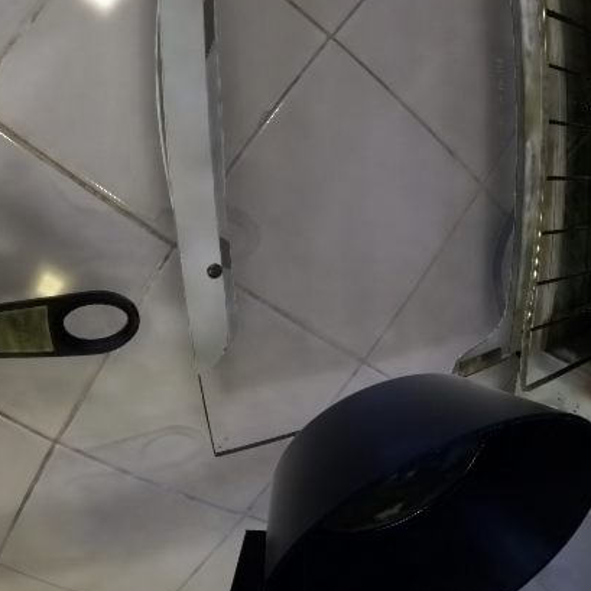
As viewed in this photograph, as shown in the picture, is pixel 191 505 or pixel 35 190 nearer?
pixel 35 190

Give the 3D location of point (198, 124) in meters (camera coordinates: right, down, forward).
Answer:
(-0.031, -0.053, 0.134)

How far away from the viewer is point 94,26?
0.469 feet

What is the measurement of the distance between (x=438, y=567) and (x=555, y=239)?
0.531 feet

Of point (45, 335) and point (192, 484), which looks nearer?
point (45, 335)

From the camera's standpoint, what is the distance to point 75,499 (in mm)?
202

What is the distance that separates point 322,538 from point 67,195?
15.7cm

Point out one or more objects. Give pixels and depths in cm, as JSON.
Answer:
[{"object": "dark utensil", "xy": [432, 502], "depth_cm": 15.2}, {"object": "oven rack", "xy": [545, 380], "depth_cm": 17.2}]

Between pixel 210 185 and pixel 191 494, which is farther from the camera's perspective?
pixel 191 494

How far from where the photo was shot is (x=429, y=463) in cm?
14.4

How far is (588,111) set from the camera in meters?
0.186

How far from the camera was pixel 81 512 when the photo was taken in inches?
8.10

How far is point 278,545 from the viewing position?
0.089 metres

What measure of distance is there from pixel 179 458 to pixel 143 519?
4.7 cm

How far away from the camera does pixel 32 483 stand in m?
0.193

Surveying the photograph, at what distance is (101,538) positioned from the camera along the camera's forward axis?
0.704 feet

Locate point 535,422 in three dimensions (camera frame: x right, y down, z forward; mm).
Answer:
(72, 40, 123)

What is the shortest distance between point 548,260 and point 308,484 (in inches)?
7.08
